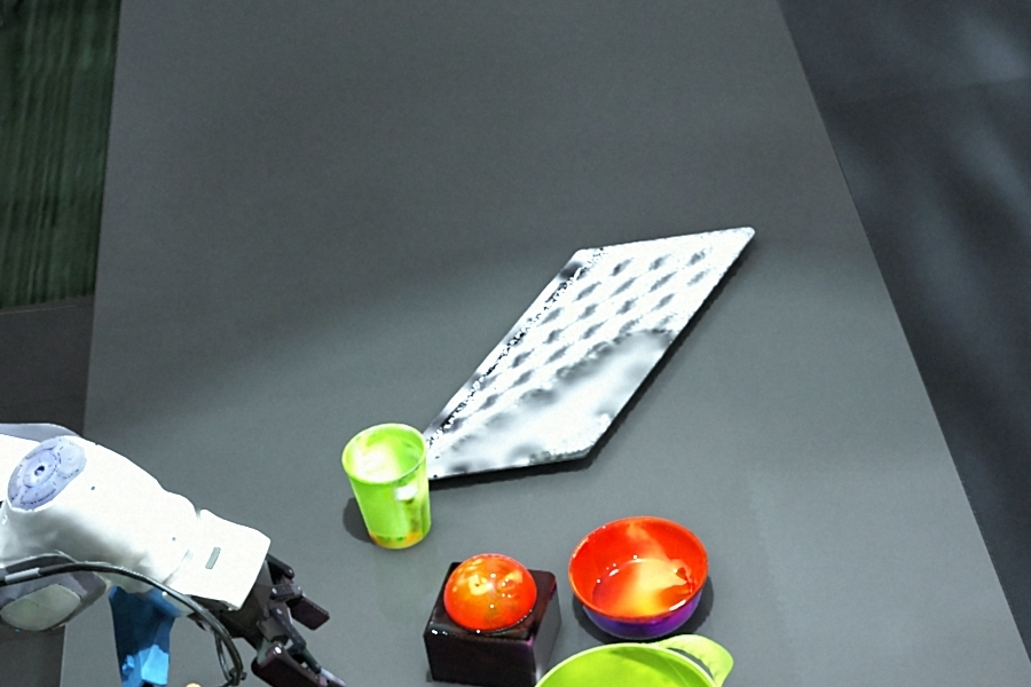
Question: What's the distance from my viewpoint to the green cup located at (x=388, y=451)?
[A] 3.5m
[B] 2.3m
Answer: B

Question: Does the green cup located at (x=388, y=451) fit in 0.04m of space side to side?
[A] Yes
[B] No
Answer: B

Question: check: width of the black box located at (x=477, y=637) < 0.2m?
[A] Yes
[B] No
Answer: A

Question: Estimate the distance between the camera and the black box located at (x=477, y=637).
[A] 1.0m
[B] 0.5m
[C] 2.1m
[D] 4.2m
Answer: C

